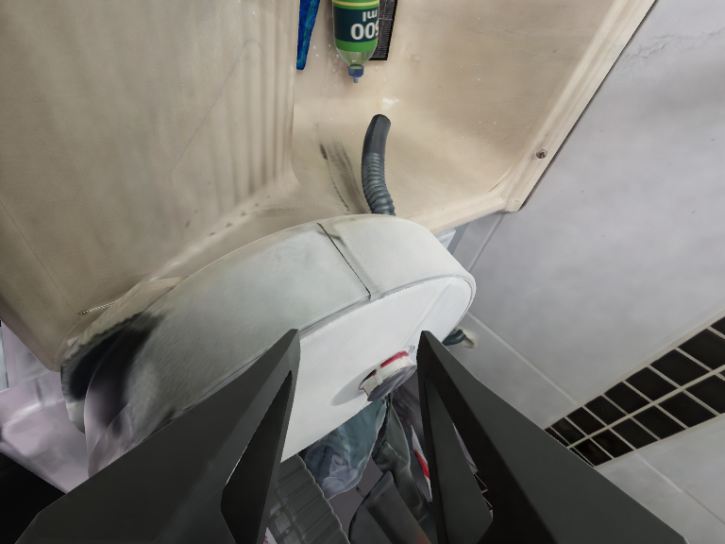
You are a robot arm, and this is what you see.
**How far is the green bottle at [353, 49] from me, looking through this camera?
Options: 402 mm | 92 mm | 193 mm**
402 mm

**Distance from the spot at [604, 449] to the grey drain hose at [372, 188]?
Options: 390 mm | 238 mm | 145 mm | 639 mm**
639 mm

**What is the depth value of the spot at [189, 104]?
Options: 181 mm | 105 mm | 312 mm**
181 mm

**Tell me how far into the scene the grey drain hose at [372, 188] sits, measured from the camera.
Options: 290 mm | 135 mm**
290 mm

